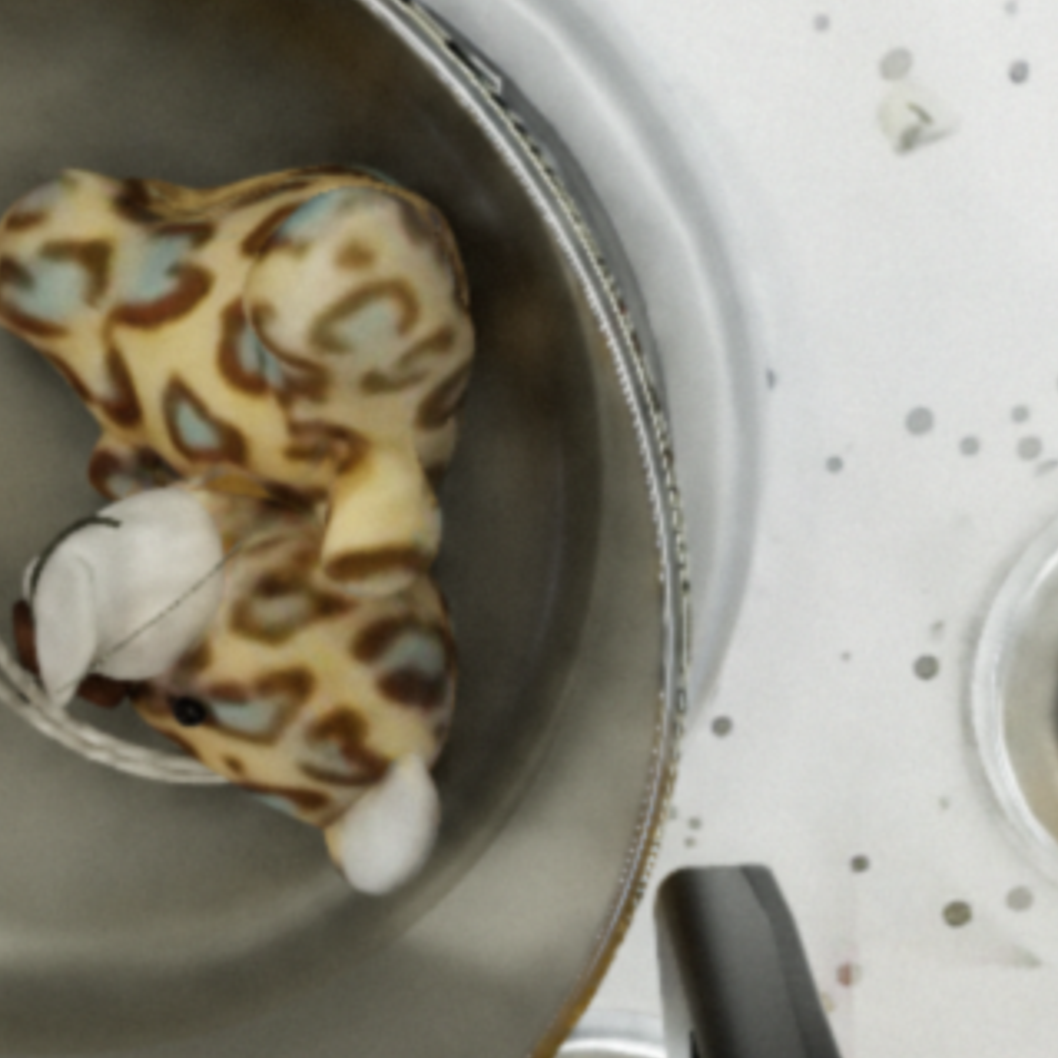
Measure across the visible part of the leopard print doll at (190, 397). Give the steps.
Actual size ≈ 5.6 cm
Endpoints: (170, 782), (201, 189)
Size in the image = √((201 - 170)² + (782 - 189)²) = 594 px
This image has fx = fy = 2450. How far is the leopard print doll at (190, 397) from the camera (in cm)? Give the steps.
Distance from the camera = focal length × actual size / size in the image = 2450 × 5.6 / 594 = 23.1 cm
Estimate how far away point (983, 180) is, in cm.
25.4
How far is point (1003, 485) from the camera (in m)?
0.264
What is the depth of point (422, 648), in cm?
22.2
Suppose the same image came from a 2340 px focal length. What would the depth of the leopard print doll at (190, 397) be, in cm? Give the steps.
Distance from the camera = focal length × actual size / size in the image = 2340 × 5.6 / 594 = 22.1 cm
